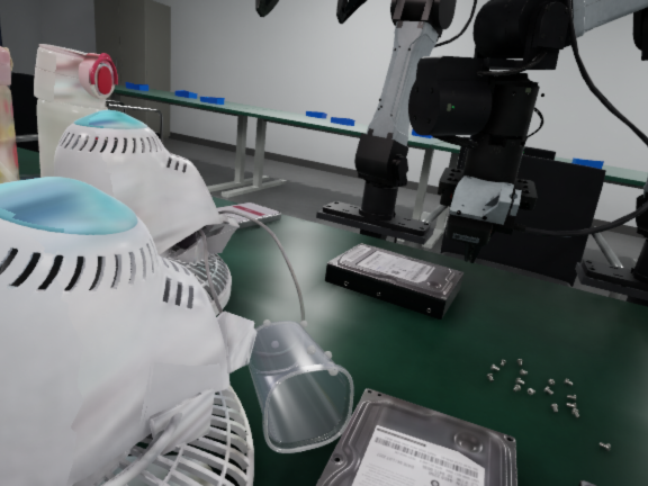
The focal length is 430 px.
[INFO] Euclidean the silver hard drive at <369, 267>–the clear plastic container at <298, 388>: 21.5 centimeters
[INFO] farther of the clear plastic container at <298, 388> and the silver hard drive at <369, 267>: the silver hard drive
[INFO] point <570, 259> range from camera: 140.5 centimeters
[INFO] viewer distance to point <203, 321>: 20.7 centimeters
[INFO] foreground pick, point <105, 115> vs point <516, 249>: point <105, 115>
